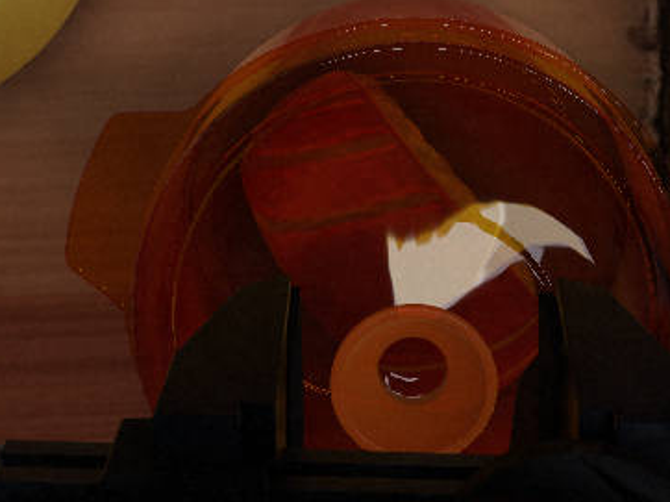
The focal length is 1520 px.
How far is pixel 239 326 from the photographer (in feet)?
0.64

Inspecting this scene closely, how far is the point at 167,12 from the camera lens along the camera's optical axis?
0.840 feet

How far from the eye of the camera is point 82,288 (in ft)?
0.90

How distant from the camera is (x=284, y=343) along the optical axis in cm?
19.0

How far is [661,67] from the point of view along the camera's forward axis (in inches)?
10.09

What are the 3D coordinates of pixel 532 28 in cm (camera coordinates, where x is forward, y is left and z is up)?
(25.5, -3.3, 3.8)

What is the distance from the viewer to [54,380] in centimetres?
28.1

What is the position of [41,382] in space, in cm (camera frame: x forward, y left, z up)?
(28.2, 5.3, -2.4)

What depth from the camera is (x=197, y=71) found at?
260 millimetres

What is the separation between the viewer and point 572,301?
20.1cm

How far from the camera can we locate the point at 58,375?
0.28 meters
